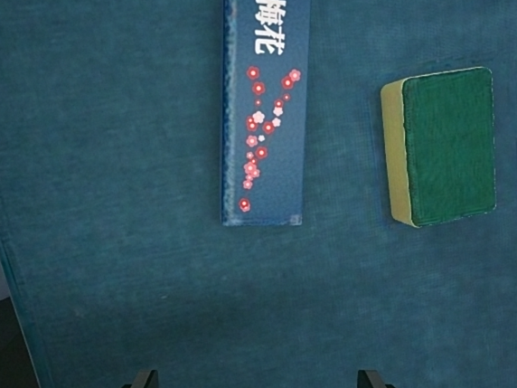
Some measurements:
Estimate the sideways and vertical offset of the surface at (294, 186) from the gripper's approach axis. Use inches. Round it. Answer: Right 1 in, up 3 in
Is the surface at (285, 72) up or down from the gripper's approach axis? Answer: Up
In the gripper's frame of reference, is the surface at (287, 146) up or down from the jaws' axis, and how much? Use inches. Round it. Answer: Up 4 in
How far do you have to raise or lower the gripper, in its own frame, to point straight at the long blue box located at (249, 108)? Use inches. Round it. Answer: Up 5 in
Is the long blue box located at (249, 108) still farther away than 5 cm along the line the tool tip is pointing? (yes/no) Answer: Yes
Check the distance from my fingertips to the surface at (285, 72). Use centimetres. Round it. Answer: 17 cm
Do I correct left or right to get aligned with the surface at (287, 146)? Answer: Right
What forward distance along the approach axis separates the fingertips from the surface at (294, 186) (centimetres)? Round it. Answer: 8 cm
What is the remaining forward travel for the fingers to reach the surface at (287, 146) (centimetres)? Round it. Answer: 8 cm
